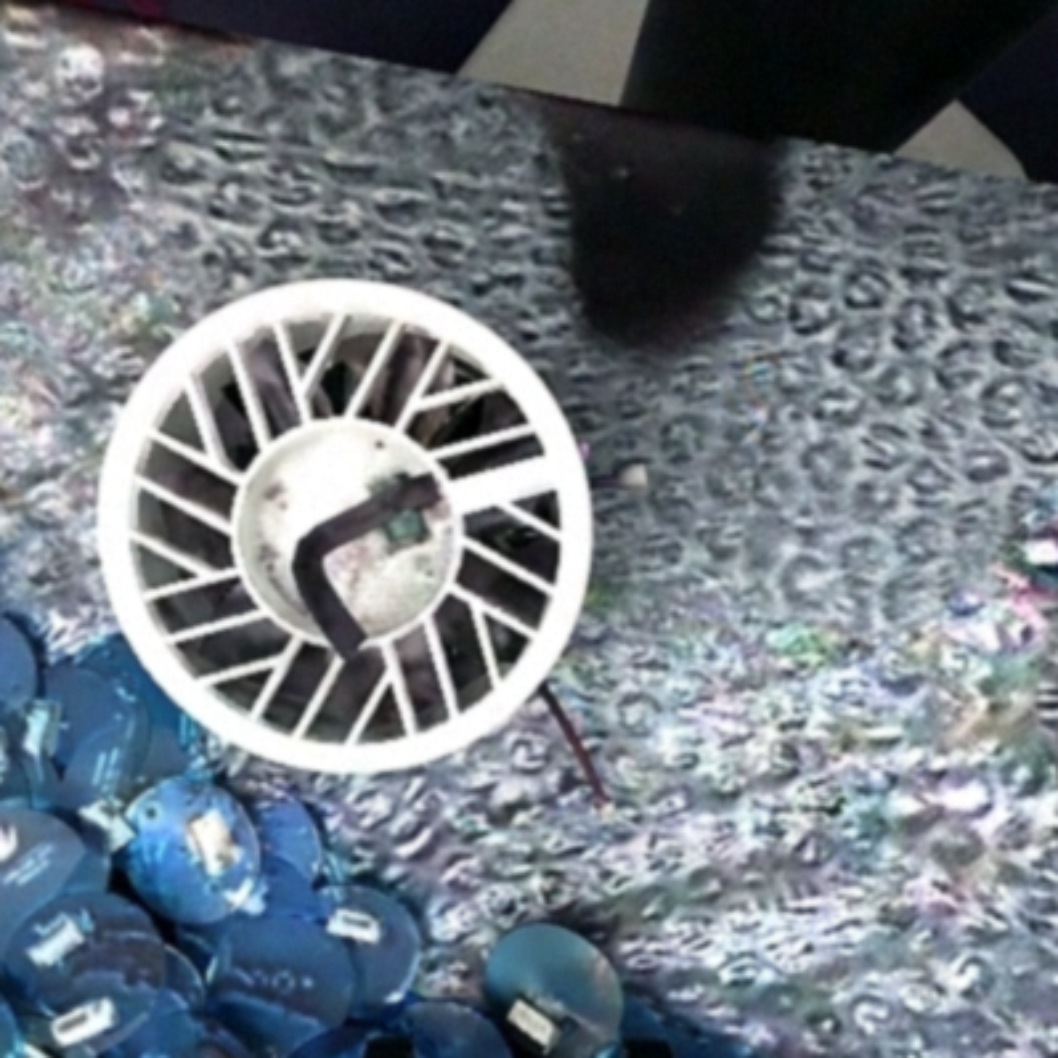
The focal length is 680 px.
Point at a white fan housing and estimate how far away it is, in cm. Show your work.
Location: (311, 515)
Endpoints: (122, 411), (568, 638)
Apparent span = √((568 − 122)² + (638 − 411)²) = 500 px
True span ≈ 7.5 cm
Depth = focal length × true span / apparent span = 680 × 7.5 / 500 = 10.2 cm
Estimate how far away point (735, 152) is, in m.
0.149
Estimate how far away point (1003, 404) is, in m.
0.154
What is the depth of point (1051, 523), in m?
0.157
